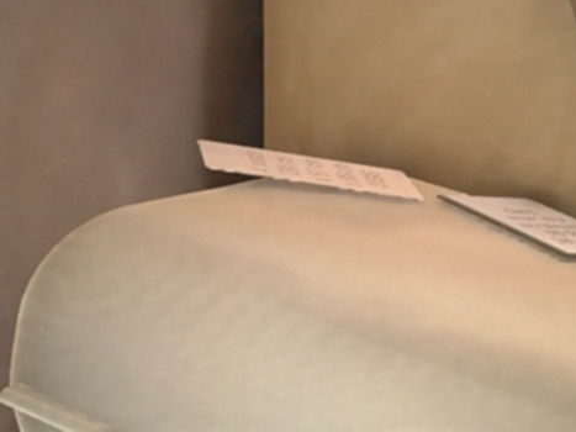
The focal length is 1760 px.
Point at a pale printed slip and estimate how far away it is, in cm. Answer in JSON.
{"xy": [399, 179], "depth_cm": 78.8}
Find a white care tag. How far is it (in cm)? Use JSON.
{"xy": [551, 227], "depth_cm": 74.9}
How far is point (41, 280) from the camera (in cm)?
66.9
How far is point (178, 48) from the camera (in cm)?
86.7
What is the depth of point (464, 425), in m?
0.588
